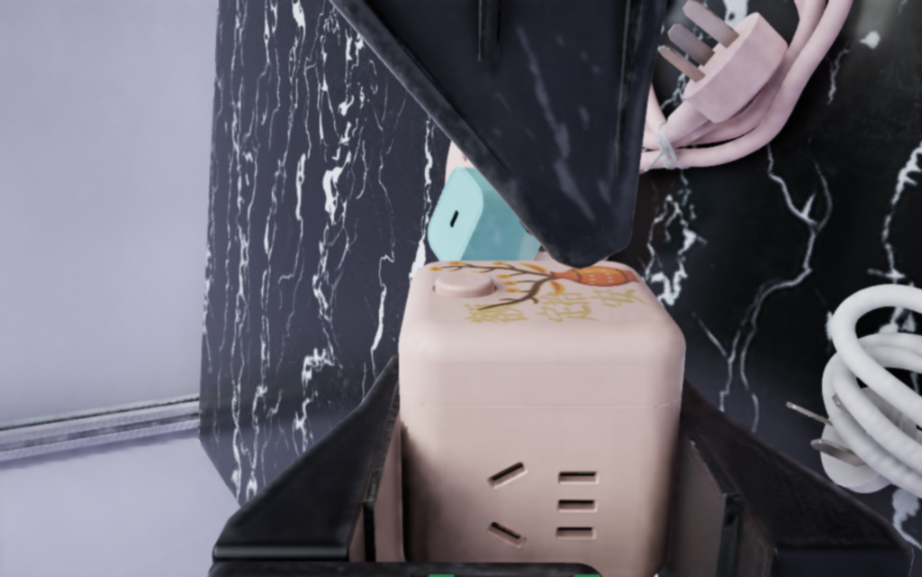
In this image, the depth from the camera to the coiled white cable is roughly 23.7 cm.
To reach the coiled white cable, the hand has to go right.
